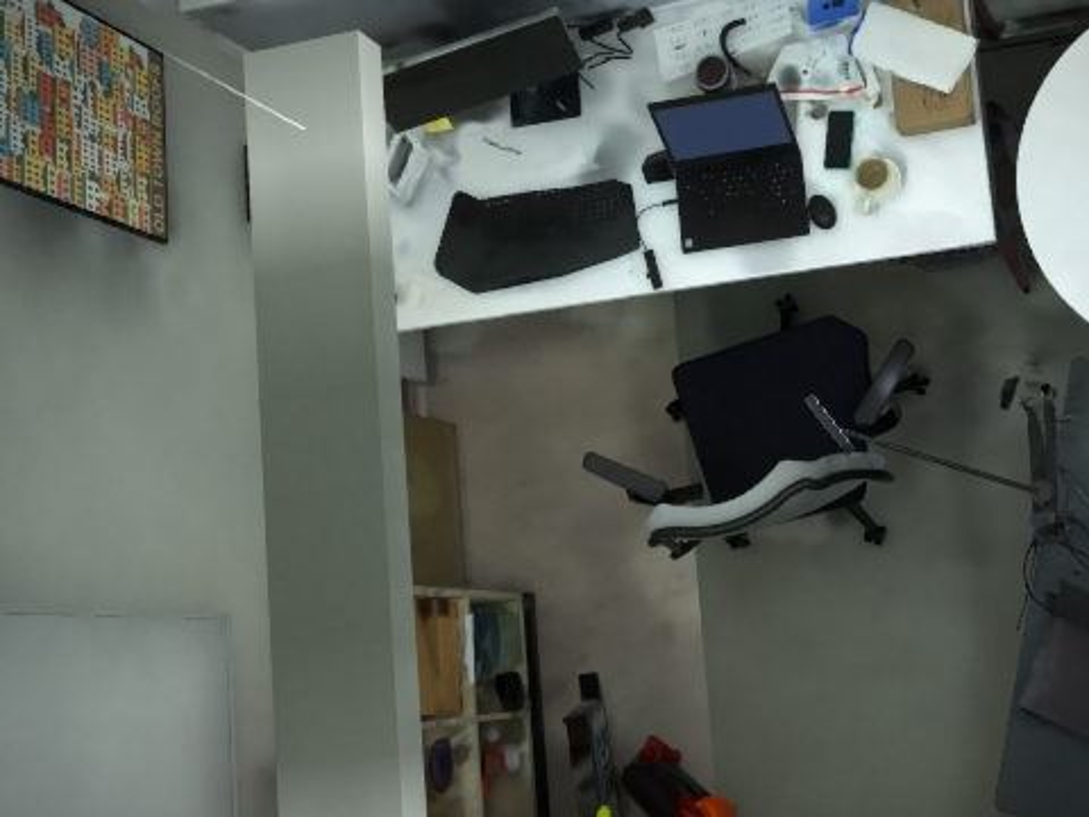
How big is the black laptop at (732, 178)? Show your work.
Physical size ≈ 38.3 cm
Opposite edges: (717, 91), (744, 244)
Apparent size = √((744 - 717)² + (244 - 91)²) = 155 px
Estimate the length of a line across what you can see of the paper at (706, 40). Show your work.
Physical size ≈ 35.2 cm
Opposite edges: (658, 56), (789, 15)
Apparent size = √((789 - 658)² + (56 - 15)²) = 137 px
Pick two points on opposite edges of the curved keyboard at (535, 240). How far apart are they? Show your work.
Physical size ≈ 23.9 cm
Opposite edges: (532, 190), (538, 281)
Apparent size = √((538 - 532)² + (281 - 190)²) = 91 px
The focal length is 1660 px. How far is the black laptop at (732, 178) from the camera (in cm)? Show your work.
Distance = focal length × physical size / apparent size = 1660 × 38.3 / 155 = 410.2 cm
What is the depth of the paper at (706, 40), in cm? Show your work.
Distance = focal length × physical size / apparent size = 1660 × 35.2 / 137 = 426.5 cm
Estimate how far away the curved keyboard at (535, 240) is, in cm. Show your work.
Distance = focal length × physical size / apparent size = 1660 × 23.9 / 91 = 436.0 cm
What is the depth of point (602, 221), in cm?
423.4
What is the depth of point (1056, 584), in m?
3.758
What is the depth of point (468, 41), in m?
3.862
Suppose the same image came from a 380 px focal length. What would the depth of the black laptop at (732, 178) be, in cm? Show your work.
Distance = focal length × physical size / apparent size = 380 × 38.3 / 155 = 93.9 cm
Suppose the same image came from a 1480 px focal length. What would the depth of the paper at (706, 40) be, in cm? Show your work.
Distance = focal length × physical size / apparent size = 1480 × 35.2 / 137 = 380.3 cm
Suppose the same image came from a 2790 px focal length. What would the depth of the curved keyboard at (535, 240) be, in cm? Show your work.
Distance = focal length × physical size / apparent size = 2790 × 23.9 / 91 = 732.8 cm
